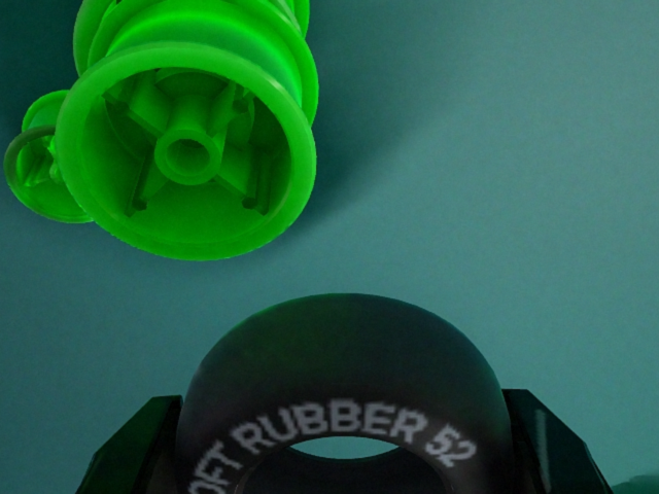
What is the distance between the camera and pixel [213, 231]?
128 mm.
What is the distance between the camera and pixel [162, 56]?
108 mm.
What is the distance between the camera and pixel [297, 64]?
129 mm.
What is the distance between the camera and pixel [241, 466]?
121 mm.
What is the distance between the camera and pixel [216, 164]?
119 mm.
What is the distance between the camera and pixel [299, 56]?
128 mm.
